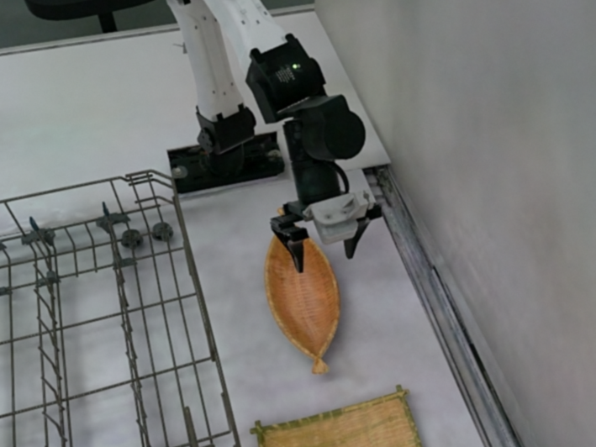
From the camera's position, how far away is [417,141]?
99.3 cm

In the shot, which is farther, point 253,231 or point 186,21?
point 253,231

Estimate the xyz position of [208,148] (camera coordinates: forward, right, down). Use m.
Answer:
(1.009, -0.147, -0.124)

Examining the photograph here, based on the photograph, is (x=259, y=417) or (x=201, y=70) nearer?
(x=259, y=417)

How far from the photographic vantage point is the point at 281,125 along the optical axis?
3.888 feet

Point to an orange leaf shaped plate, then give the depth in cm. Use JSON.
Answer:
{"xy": [303, 293], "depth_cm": 94.9}

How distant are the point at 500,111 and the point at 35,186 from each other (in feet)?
2.608

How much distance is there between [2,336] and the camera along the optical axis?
0.911 metres

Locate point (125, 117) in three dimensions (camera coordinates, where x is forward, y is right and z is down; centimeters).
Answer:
(119.6, -33.6, -20.7)

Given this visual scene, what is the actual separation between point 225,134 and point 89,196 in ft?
0.941

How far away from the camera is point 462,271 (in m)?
0.932

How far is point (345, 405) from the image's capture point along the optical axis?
2.778ft

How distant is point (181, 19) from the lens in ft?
2.884

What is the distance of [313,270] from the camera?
96.2 cm

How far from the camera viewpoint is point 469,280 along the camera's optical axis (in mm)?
915

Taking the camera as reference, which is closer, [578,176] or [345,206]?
[578,176]

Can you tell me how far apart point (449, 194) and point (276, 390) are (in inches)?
15.18

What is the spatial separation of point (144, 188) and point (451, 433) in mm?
651
